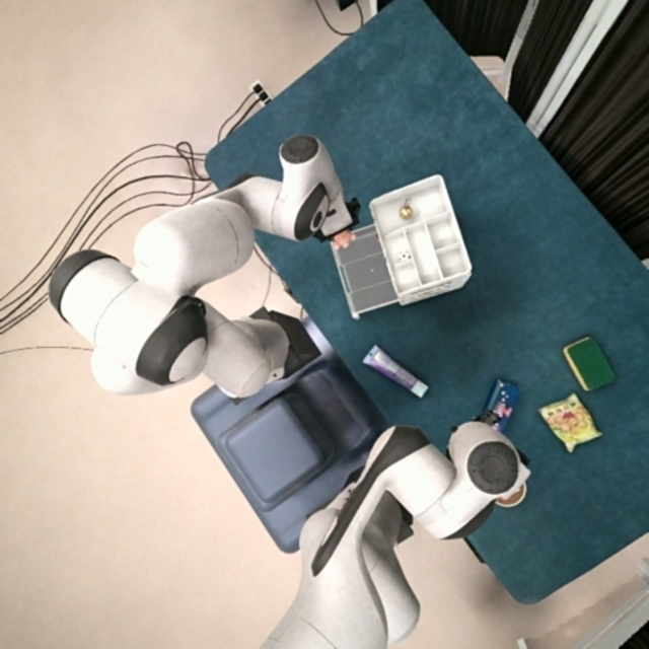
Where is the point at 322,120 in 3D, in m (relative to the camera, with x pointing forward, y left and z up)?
(1.337, 0.004, 0.537)

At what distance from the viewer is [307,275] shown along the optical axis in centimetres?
131.9

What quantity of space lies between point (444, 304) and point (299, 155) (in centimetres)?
56.5

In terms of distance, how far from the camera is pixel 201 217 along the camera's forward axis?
664 mm

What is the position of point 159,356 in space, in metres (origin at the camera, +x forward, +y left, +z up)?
(0.601, 0.195, -0.038)

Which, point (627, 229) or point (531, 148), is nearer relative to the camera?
point (531, 148)

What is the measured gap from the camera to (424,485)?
2.366 ft

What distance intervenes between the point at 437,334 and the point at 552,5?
889 millimetres

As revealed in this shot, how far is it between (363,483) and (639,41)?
88.8cm

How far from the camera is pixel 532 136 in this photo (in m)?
1.246

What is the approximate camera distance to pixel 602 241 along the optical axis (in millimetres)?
1205

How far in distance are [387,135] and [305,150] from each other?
0.497m

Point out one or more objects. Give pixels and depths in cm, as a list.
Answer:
- white drawer cabinet (446, 248): 104.3 cm
- purple toothpaste tube (387, 363): 125.2 cm
- yellow snack bag (573, 429): 116.9 cm

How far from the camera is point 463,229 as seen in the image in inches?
49.60

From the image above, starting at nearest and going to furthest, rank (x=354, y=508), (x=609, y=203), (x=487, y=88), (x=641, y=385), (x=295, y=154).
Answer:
(x=354, y=508) → (x=295, y=154) → (x=641, y=385) → (x=487, y=88) → (x=609, y=203)

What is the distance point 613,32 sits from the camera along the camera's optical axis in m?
0.914

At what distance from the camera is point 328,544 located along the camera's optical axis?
66.5 centimetres

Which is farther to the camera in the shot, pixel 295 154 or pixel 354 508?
pixel 295 154
